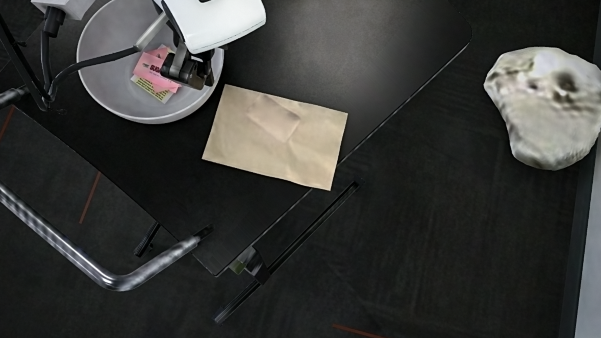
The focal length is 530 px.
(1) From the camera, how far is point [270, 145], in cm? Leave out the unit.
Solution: 67.3
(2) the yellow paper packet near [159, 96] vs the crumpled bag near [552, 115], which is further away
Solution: crumpled bag
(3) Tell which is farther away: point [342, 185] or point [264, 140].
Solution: point [342, 185]
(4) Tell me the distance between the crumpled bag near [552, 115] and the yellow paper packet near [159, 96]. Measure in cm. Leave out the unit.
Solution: 128.5
